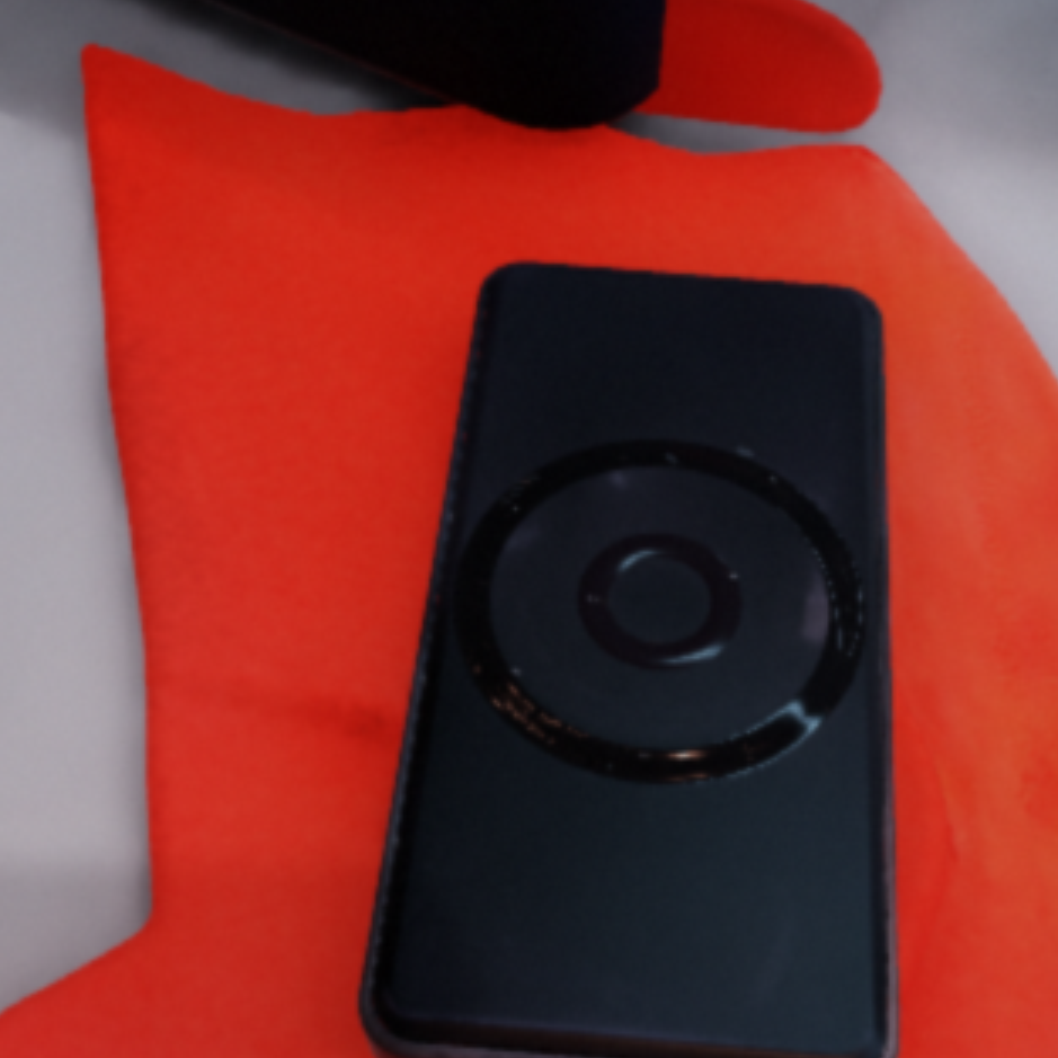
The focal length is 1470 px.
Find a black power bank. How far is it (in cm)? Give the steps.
Position in the image: (677, 765)
Edge pixels: (416, 667), (892, 708)
Apparent span = √((892 - 416)² + (708 - 667)²) = 478 px
True span ≈ 6.9 cm
Distance from the camera = focal length × true span / apparent span = 1470 × 6.9 / 478 = 21.2 cm
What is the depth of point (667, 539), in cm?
22.4
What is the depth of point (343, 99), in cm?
30.5
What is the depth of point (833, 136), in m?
0.297
